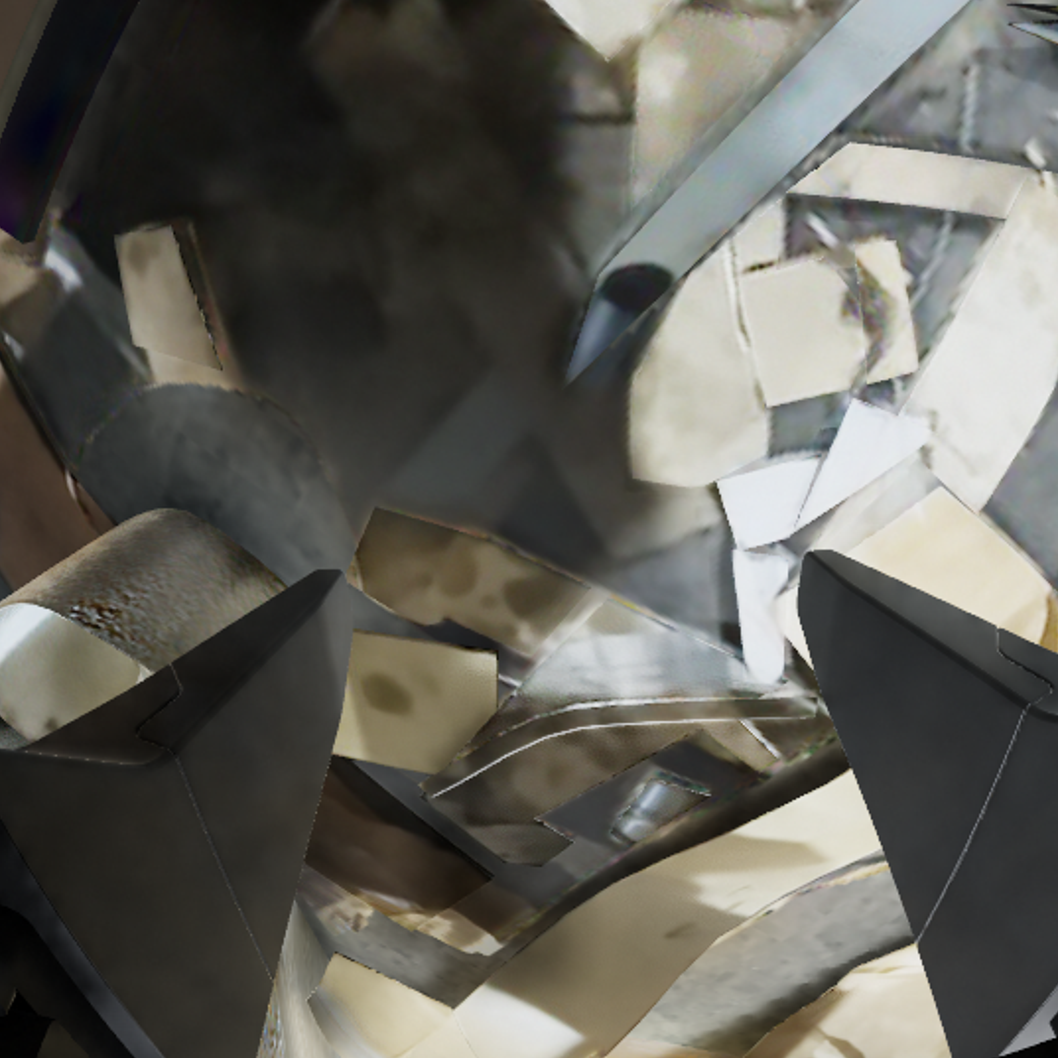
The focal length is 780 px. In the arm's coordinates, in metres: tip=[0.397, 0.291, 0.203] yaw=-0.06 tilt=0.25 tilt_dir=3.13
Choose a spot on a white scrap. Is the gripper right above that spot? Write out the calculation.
White scrap: pixel (757, 517)
Going straight down, the gripper lands at: (648, 369)
Gap right in the picture ≈ 0.035 m
Gap up in the picture ≈ -0.042 m
Picture right, in the arm's axes = (cos(yaw), sin(yaw)) = (cos(-0.06), sin(-0.06)) = (0.998, -0.060)
Picture up, in the arm's axes = (-sin(yaw), cos(yaw)) = (0.060, 0.998)
Move = gap right × picture right + gap up × picture up = 0.035 × (0.998, -0.060) + (-0.042) × (0.060, 0.998) = (0.032, -0.044) m
New position = tip + move = (0.397, 0.291) + (0.032, -0.044) = (0.429, 0.247) m
Length of the move = √(0.032² + (-0.044)²) = 0.054 m
Lined up (within 0.02 m)? 0.054 ≥ 0.02, so no
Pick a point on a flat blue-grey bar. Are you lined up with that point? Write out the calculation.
Flat blue-grey bar: pixel (828, 64)
Going straight down, the gripper lands at: (648, 369)
Gap right in the picture ≈ 0.050 m
Gap up in the picture ≈ 0.089 m
Picture right, in the arm's axes = (cos(yaw), sin(yaw)) = (cos(-0.06), sin(-0.06)) = (0.998, -0.060)
Picture up, in the arm's axes = (-sin(yaw), cos(yaw)) = (0.060, 0.998)
Move = gap right × picture right + gap up × picture up = 0.050 × (0.998, -0.060) + 0.089 × (0.060, 0.998) = (0.055, 0.086) m
New position = tip + move = (0.397, 0.291) + (0.055, 0.086) = (0.452, 0.377) m
Length of the move = √(0.055² + 0.086²) = 0.102 m
Lined up (within 0.02 m)? 0.102 ≥ 0.02, so no
